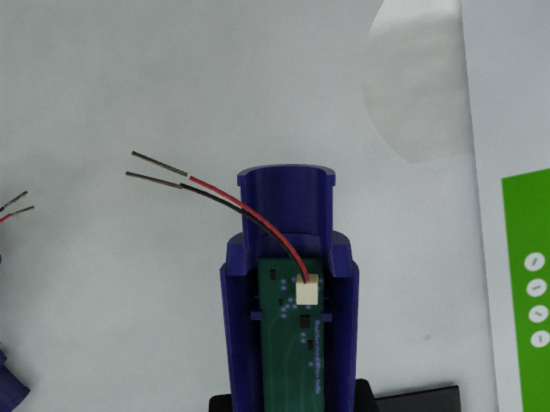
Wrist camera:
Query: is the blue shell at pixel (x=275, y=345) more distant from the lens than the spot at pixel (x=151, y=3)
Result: no
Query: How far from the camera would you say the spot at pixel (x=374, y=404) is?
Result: about 15.9 cm
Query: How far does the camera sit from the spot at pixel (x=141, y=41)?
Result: about 20.3 cm
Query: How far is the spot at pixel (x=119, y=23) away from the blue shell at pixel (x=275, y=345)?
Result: about 13.4 cm
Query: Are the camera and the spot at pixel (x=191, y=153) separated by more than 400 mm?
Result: no
